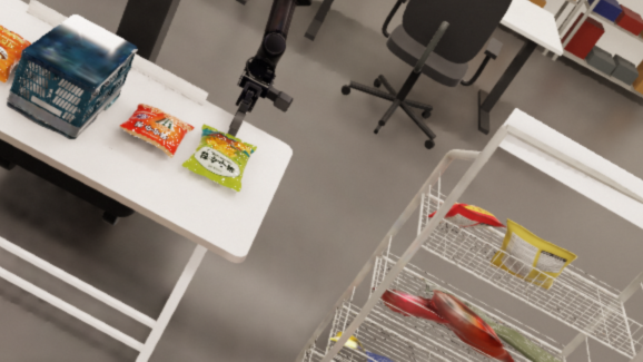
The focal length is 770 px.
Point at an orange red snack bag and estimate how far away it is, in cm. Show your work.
Location: (154, 128)
Edges: (133, 113), (181, 141)
Size in the image = sqrt((181 - 133)^2 + (141 - 113)^2) = 56 px
True size ≈ 15.4 cm
Distance from the camera = focal length * true size / size in the image = 770 * 15.4 / 56 = 211.8 cm
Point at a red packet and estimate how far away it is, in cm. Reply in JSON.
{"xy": [402, 301], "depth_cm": 209.7}
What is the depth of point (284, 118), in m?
4.104
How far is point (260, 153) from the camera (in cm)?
232.8
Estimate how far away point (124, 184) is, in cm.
194.3
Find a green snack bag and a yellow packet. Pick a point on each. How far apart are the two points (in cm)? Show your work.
Green snack bag: at (217, 157), depth ≈ 212.6 cm
Yellow packet: at (524, 251), depth ≈ 193.2 cm
Offset across the image ≈ 81.8 cm
Depth offset = 212.6 - 193.2 = 19.4 cm
Distance = sqrt(offset across the image^2 + depth offset^2) = sqrt(81.8^2 + 19.4^2) = 84.1 cm
